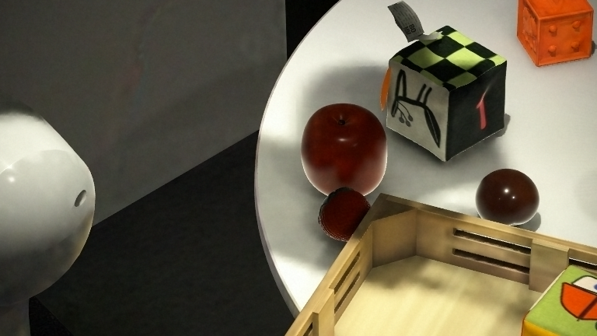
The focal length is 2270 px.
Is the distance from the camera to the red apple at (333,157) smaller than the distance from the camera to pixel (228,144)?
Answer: yes
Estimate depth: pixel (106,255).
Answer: The camera's distance to pixel (106,255) comes out to 10.0ft.
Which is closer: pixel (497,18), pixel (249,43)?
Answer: Checking pixel (497,18) against pixel (249,43), the one with less depth is pixel (497,18).
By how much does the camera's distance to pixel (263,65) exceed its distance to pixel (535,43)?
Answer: The depth of pixel (263,65) exceeds that of pixel (535,43) by 3.6ft.
